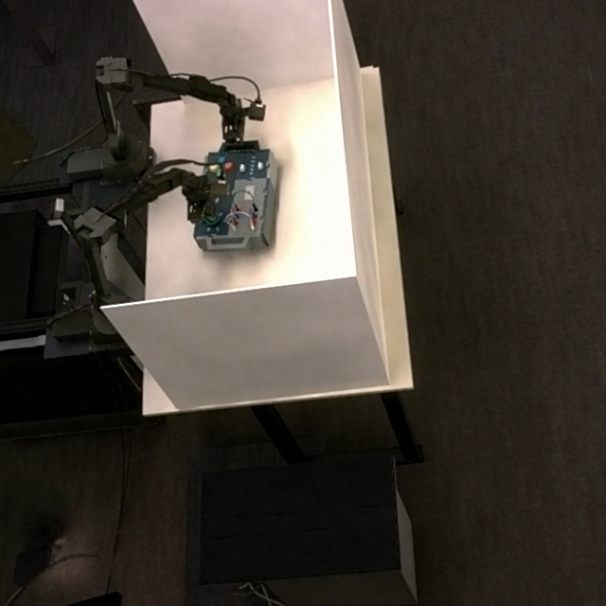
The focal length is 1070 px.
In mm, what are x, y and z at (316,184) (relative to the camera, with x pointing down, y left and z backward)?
(-372, -43, -3334)

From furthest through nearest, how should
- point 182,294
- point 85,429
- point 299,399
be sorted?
1. point 85,429
2. point 182,294
3. point 299,399

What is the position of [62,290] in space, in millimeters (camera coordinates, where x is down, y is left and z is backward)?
(-39, 728, -3232)

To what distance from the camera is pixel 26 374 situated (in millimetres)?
3639

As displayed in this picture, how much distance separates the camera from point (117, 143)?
10.611 feet

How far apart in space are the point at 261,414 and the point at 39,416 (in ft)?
3.158

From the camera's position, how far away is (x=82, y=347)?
3107mm

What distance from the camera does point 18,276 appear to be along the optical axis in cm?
334.6

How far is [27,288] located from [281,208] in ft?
2.719

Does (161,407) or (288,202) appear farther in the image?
(288,202)

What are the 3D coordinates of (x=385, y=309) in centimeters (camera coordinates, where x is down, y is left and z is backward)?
(1.8, -23.9, -307.8)

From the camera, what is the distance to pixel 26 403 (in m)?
3.759

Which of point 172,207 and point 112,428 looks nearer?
point 172,207

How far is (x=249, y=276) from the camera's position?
3228mm

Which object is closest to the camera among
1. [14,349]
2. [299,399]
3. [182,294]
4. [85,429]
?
[299,399]

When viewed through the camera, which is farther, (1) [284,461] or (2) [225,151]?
(1) [284,461]

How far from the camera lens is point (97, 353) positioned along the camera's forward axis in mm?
3094

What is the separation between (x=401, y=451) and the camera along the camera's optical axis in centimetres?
362.4

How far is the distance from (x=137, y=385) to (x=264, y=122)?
996 mm

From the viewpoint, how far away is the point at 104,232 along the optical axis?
2.756 m

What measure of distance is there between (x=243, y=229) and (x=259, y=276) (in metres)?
0.148

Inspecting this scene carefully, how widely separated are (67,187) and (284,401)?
3.397ft

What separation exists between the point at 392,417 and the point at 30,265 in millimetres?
1229
